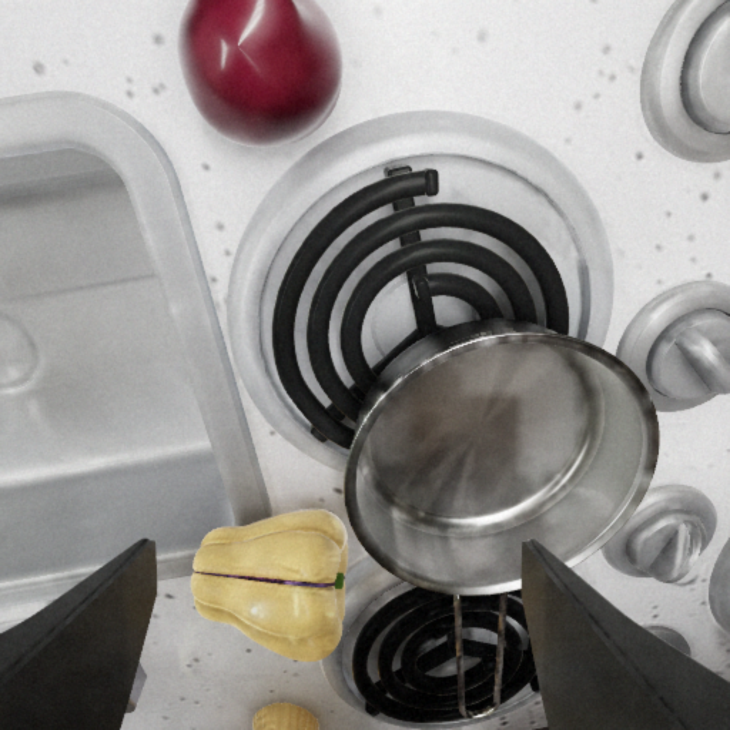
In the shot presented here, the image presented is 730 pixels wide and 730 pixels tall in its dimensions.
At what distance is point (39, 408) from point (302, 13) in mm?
232

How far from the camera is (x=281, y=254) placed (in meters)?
0.163

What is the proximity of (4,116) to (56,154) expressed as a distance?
1.5 centimetres

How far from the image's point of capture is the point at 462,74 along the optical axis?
0.151 metres

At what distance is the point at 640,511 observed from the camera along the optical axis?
0.737ft

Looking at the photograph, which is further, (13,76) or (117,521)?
(117,521)

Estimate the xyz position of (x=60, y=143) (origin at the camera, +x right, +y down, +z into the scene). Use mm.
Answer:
(-87, -63, 146)

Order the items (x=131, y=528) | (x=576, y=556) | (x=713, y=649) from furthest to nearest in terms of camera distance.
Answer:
(x=713, y=649) > (x=131, y=528) > (x=576, y=556)

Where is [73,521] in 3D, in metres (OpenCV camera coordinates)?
(-0.137, 0.073, 0.241)

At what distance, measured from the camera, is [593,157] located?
0.164 m

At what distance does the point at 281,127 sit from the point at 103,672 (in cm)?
11.9

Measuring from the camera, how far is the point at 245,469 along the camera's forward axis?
0.199m

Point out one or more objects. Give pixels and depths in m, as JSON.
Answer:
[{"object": "yellow bell pepper", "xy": [290, 561], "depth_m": 0.173}, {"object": "dark red toy food", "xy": [234, 81], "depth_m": 0.112}, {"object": "stove knob", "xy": [672, 551], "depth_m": 0.224}, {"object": "silver pan", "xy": [465, 412], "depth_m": 0.177}]

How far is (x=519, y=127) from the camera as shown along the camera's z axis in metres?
0.159

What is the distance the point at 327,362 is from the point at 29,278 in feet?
0.520

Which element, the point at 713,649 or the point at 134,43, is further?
the point at 713,649

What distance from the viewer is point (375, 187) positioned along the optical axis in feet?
0.476

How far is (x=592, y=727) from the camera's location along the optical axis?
7.3 centimetres
